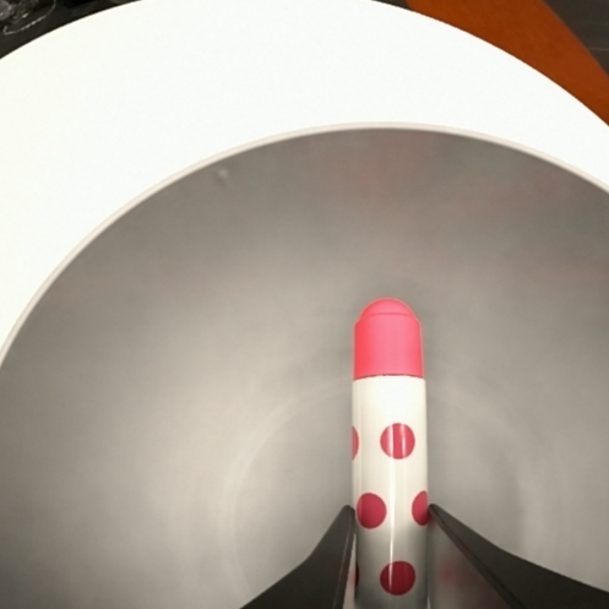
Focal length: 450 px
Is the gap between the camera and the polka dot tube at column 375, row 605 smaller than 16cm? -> yes
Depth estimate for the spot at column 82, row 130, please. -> about 19.2cm
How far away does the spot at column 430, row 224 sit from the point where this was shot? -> about 10.8cm
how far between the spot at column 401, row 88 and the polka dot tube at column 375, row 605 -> about 19.1cm
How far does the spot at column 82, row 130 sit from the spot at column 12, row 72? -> about 11.4cm
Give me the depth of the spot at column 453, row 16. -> about 128.0cm
